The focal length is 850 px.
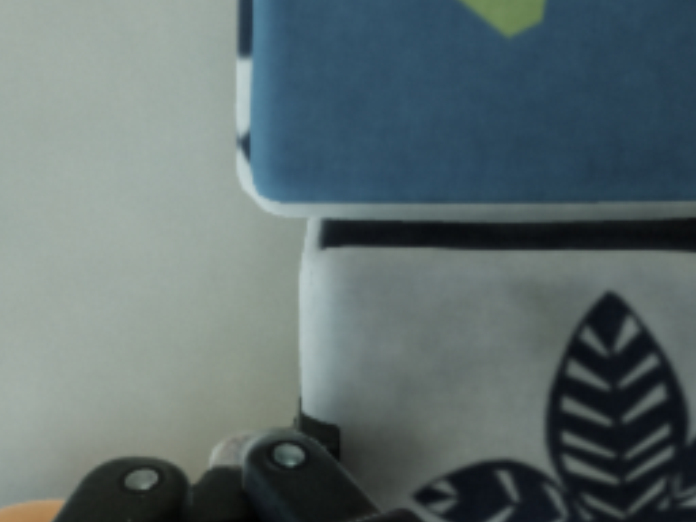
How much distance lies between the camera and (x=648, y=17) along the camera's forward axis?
0.117m

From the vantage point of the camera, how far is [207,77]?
0.198 m

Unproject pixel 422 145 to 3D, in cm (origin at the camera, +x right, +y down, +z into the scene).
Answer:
(1.1, -1.7, 12.0)

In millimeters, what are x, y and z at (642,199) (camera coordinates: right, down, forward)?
(43, -9, 125)

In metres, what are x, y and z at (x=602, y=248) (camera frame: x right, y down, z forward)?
(0.037, -0.002, 0.126)

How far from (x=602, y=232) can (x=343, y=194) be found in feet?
0.128

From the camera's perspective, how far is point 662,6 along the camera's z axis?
0.117 meters

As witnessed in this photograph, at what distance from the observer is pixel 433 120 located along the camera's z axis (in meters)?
0.120

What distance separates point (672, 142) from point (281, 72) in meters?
0.056

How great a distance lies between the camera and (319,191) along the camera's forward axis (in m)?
0.123

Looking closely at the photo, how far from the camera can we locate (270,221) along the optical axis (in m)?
0.208

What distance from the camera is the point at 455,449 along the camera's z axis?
0.130m

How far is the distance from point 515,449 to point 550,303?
0.022m

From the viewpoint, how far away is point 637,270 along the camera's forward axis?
125mm

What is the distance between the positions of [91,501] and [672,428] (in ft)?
0.274

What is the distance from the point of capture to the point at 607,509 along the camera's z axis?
0.434 feet
